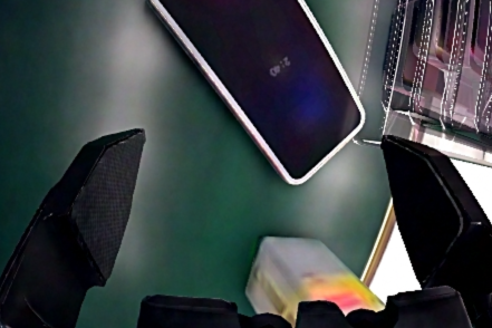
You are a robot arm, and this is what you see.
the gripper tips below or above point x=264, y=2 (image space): below
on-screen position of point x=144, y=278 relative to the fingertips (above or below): below
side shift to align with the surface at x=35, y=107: 124 mm left
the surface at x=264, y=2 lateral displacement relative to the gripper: 3 mm right
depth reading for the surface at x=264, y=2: 162 mm
